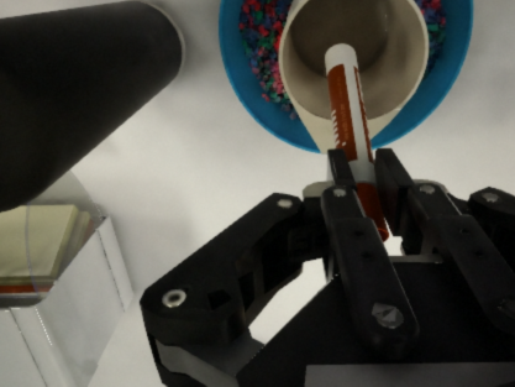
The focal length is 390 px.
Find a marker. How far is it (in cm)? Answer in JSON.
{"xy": [362, 170], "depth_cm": 16.8}
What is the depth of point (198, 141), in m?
0.380
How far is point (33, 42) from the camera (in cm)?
16.1
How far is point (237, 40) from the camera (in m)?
0.290
